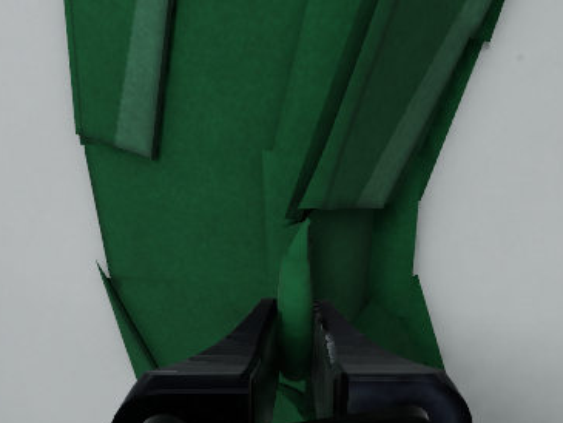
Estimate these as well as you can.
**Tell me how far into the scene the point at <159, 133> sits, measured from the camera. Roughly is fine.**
Approx. 20 cm

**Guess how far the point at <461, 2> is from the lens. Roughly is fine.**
Approx. 13 cm

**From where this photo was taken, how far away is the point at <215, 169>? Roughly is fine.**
Approx. 20 cm

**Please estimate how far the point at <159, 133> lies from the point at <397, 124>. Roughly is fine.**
Approx. 12 cm

